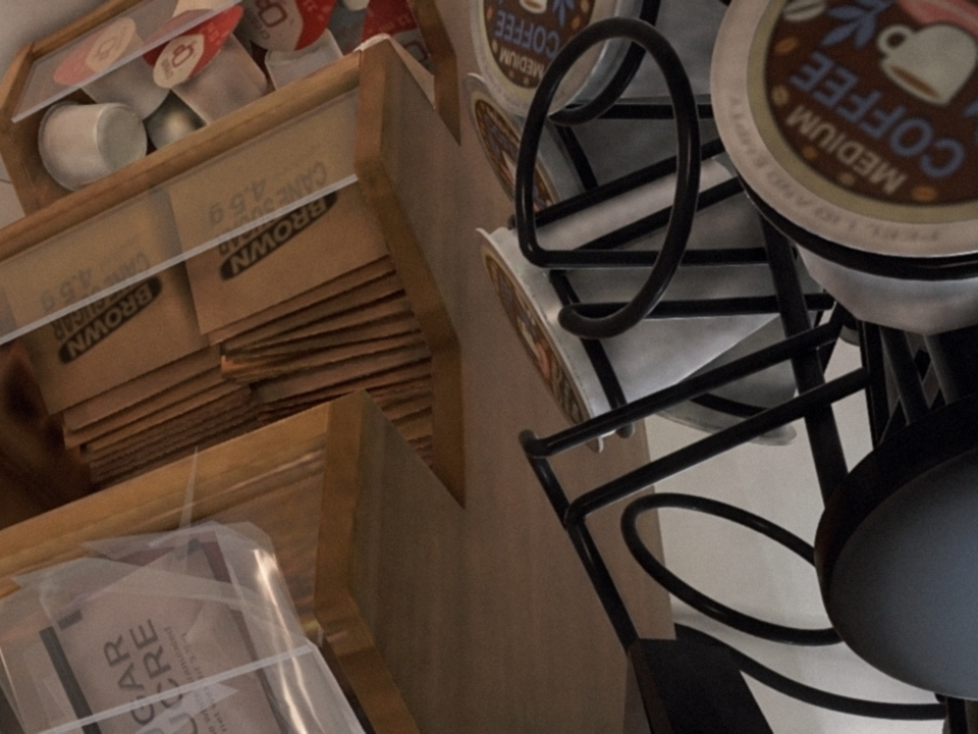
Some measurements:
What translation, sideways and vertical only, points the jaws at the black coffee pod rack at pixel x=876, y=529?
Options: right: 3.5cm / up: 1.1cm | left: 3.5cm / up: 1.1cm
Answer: right: 3.5cm / up: 1.1cm
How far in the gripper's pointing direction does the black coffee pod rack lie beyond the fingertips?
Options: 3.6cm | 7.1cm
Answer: 3.6cm
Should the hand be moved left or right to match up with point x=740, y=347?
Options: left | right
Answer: right
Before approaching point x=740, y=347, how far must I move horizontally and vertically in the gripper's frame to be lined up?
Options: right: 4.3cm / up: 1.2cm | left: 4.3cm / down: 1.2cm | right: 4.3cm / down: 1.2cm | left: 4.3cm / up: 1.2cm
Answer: right: 4.3cm / up: 1.2cm
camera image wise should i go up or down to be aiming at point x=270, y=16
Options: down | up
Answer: up
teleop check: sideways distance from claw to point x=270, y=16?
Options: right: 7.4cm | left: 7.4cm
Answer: left: 7.4cm
